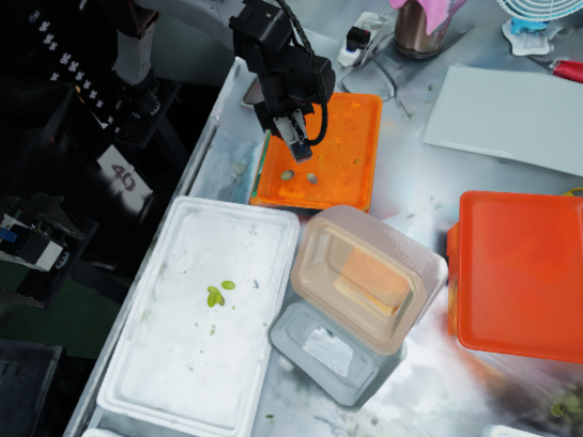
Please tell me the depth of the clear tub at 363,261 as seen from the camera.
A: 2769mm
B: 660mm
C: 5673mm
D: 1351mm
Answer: B: 660mm
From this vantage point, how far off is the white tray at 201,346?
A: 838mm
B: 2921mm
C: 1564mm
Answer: A: 838mm
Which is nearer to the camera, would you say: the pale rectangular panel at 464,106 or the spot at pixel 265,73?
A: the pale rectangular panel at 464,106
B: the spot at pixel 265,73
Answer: B: the spot at pixel 265,73
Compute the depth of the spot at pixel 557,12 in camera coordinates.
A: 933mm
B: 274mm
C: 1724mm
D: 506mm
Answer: A: 933mm
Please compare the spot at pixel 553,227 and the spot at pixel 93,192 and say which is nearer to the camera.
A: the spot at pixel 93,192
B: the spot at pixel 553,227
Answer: B: the spot at pixel 553,227
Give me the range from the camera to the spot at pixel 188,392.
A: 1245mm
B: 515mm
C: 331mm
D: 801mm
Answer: D: 801mm
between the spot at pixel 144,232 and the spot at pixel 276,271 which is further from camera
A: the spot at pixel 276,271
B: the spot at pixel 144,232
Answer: B: the spot at pixel 144,232
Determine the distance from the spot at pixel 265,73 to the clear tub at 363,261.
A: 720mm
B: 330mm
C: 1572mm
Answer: B: 330mm
